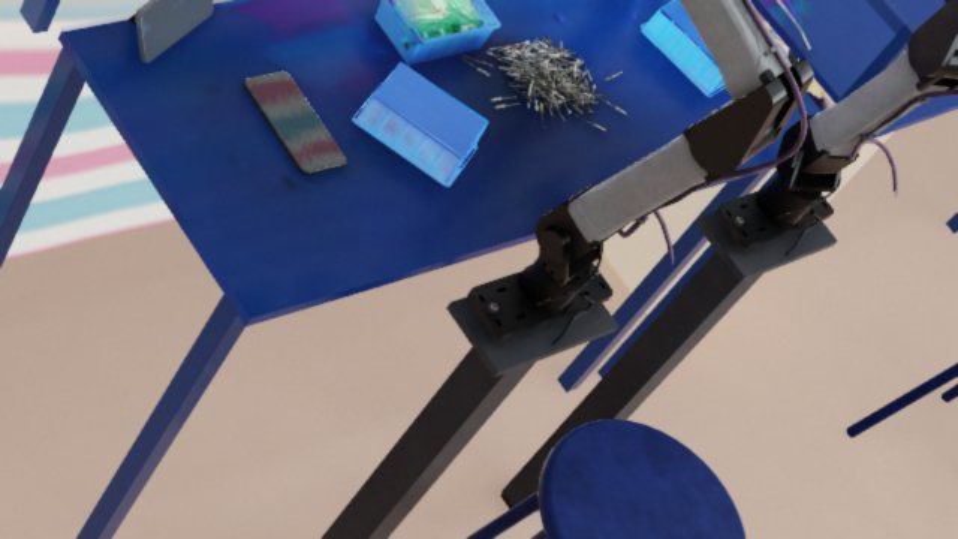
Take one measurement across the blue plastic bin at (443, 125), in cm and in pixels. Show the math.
Real span ≈ 10.2 cm
Opposite edges: (399, 155), (443, 91)
Span in pixels = √((443 − 399)² + (155 − 91)²) = 78 px
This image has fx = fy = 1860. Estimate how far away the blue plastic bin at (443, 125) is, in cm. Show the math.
Distance from the camera = focal length × real span ÷ span in pixels = 1860 × 10.2 ÷ 78 = 243.2 cm
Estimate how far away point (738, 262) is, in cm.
246.2
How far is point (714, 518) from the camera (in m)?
2.570
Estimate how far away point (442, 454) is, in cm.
239.4
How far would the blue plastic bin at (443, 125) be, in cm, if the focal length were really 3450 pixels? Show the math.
Distance from the camera = focal length × real span ÷ span in pixels = 3450 × 10.2 ÷ 78 = 451.2 cm
